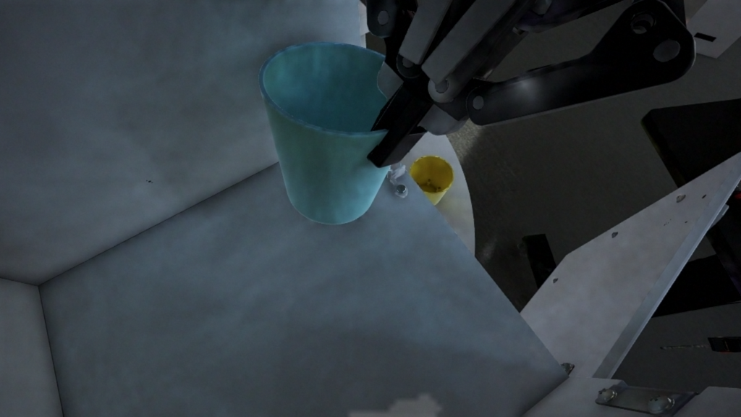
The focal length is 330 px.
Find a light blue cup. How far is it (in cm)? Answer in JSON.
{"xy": [330, 172], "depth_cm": 15.8}
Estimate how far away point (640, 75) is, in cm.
9.3
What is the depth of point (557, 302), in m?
0.38
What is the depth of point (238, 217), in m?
0.25
